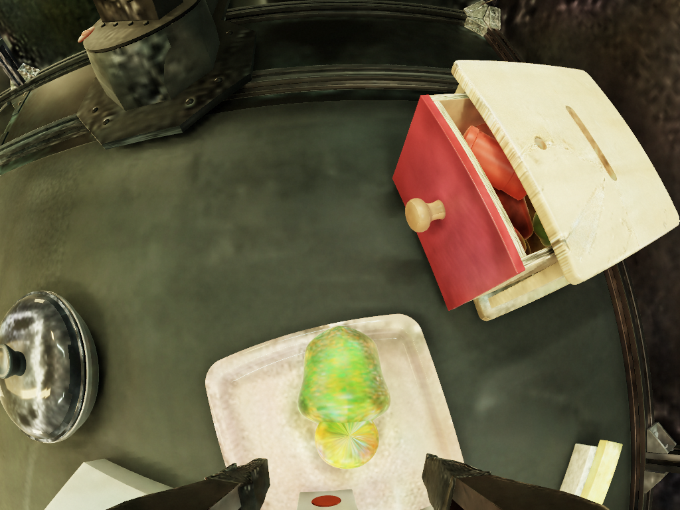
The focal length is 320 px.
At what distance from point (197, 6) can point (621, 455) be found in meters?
0.570

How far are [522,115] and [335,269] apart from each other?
16.1cm

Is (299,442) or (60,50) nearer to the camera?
(299,442)

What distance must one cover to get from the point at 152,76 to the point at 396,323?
0.928 feet

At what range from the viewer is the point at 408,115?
289 millimetres

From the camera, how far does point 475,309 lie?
0.225 m

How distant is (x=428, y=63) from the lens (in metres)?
0.327

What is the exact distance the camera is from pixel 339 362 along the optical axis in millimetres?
161

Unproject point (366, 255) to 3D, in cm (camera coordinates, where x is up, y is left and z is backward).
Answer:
(0.0, -1.9, -23.5)

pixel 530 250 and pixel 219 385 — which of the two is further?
pixel 530 250

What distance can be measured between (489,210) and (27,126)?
1.822 feet

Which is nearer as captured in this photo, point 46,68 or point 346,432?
point 346,432

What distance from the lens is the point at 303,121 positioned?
0.278m

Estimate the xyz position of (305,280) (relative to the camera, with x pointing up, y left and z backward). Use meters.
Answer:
(-0.018, 0.024, -0.226)

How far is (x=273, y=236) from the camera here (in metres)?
0.236

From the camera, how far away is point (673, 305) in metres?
0.173

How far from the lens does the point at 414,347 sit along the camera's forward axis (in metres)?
0.200
